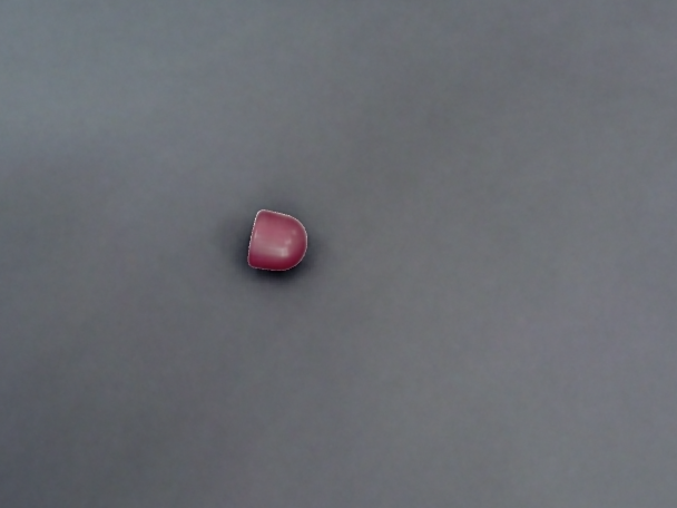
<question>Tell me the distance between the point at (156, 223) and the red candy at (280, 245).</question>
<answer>about 3.5 centimeters</answer>
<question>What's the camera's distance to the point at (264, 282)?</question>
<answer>about 12.5 centimeters</answer>
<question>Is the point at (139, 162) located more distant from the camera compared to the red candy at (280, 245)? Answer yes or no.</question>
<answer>yes</answer>
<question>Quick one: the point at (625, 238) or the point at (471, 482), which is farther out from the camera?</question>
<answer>the point at (625, 238)</answer>
